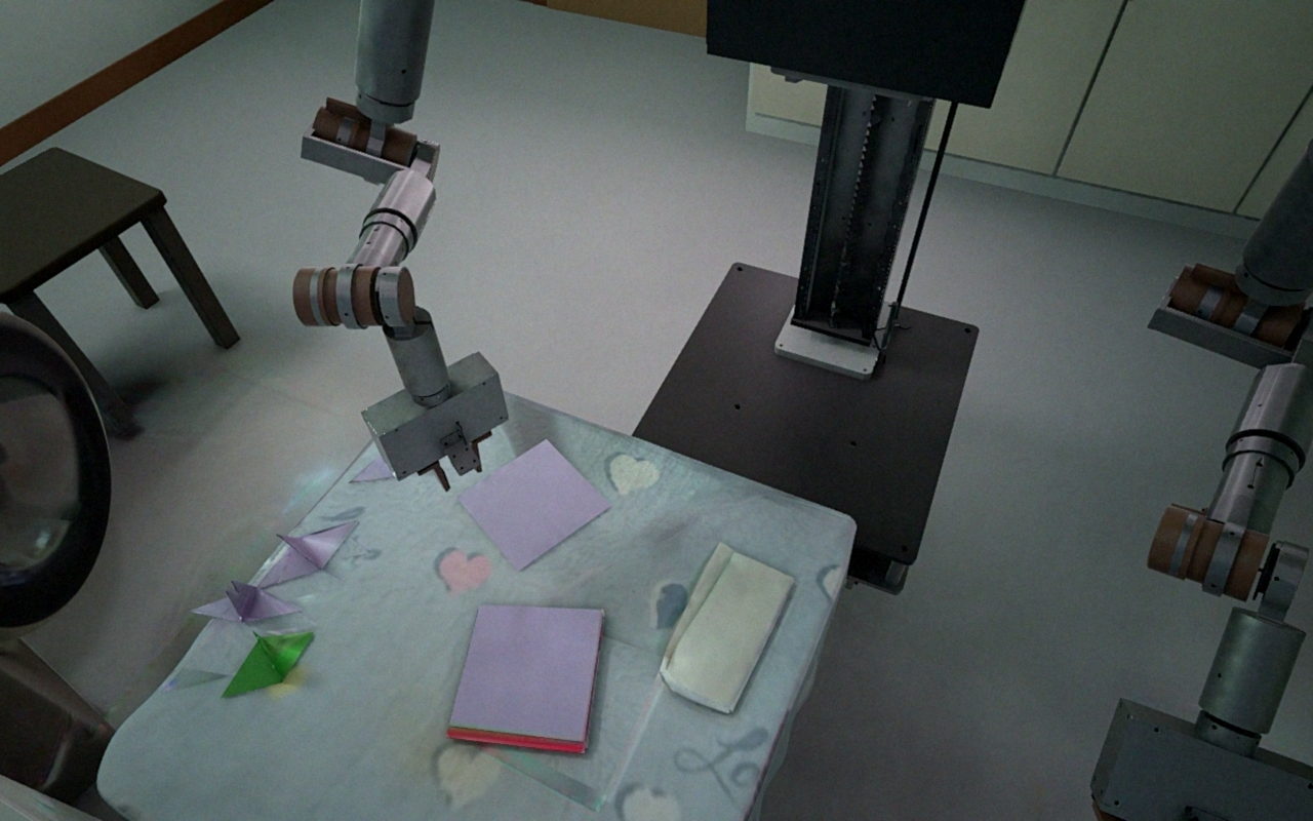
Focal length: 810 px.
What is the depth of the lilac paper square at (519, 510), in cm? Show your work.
Actual size ≈ 14.8 cm
Edges: (487, 533), (576, 471)
Size in the image = √((576 - 487)² + (533 - 471)²) = 108 px
Depth = focal length · actual size / size in the image = 810 · 14.8 / 108 = 111.0 cm
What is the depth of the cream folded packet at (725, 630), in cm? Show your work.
Actual size ≈ 10.4 cm
Edges: (684, 610), (763, 648)
Size in the image = √((763 - 684)² + (648 - 610)²) = 88 px
Depth = focal length · actual size / size in the image = 810 · 10.4 / 88 = 95.7 cm
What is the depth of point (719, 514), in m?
1.079
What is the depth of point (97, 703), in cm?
143.0
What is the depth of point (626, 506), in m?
1.091
